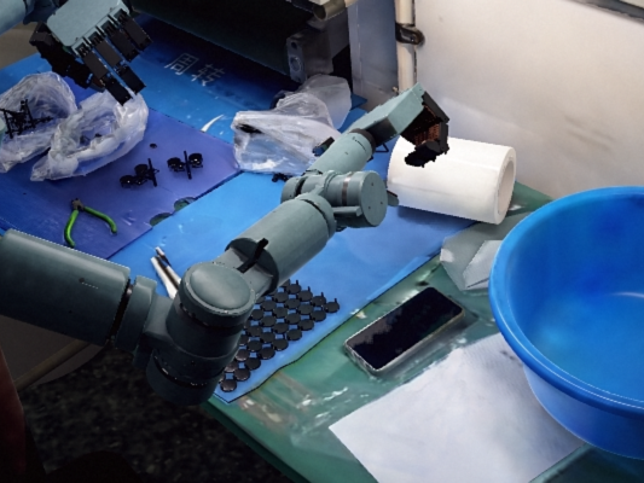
Operator: Which object has the greater depth, the green side cutters at pixel (92, 211) or the mobile phone at pixel (434, 315)?
Robot: The green side cutters
Operator: Give me the range from the camera to point (108, 209).
Robot: Around 175 cm
Operator: What's the distance from my viewpoint to the translucent plastic bag at pixel (81, 132)?
Robot: Around 191 cm
Operator: What's the distance from my viewpoint to point (300, 138)?
Robot: Around 177 cm
Operator: Determine whether point (145, 92) or point (448, 417) is closer to the camera.
Robot: Point (448, 417)
